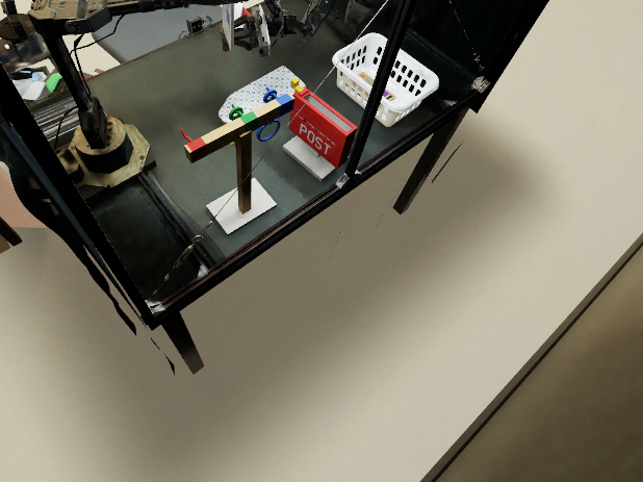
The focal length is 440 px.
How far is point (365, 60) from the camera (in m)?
1.412
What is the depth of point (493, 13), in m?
1.262
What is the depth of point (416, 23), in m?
1.531
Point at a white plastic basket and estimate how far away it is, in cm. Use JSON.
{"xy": [387, 118], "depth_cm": 126.6}
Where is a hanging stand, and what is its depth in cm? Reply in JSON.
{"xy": [246, 207], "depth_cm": 109.9}
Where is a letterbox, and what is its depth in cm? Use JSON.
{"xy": [323, 129], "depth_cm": 110.5}
